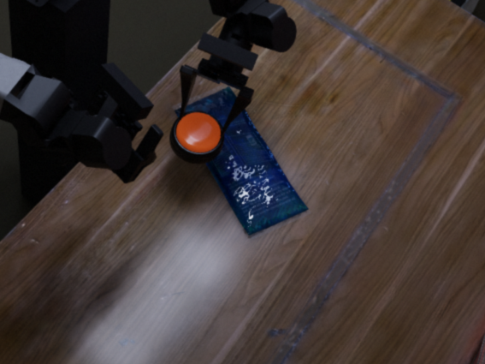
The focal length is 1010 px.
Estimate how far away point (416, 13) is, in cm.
209.2
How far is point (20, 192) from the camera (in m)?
2.624
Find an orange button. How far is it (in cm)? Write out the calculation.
Position in the image: (192, 146)
Edge pixels: (196, 111), (196, 163)
Span in the image = 163 − 111 = 52 px
True span ≈ 8.7 cm
Distance from the camera = focal length × true span ÷ span in the image = 1010 × 8.7 ÷ 52 = 169.0 cm
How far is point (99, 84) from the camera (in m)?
1.405
